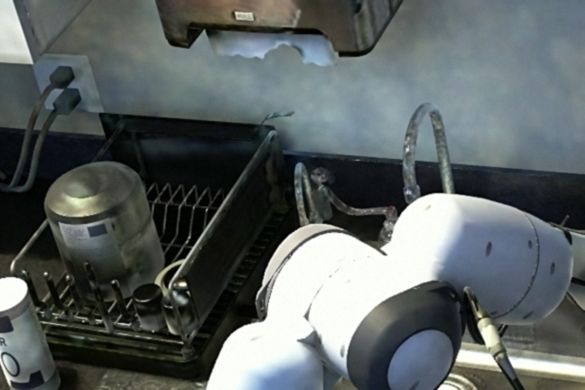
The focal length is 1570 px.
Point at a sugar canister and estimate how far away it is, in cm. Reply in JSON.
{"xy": [16, 326], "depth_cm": 220.8}
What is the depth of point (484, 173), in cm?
236.2
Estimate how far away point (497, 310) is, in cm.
144.7
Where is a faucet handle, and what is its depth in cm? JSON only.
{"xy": [393, 214], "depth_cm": 238.0}
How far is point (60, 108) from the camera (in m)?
2.597
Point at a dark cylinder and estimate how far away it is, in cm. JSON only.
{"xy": [144, 309], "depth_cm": 225.0}
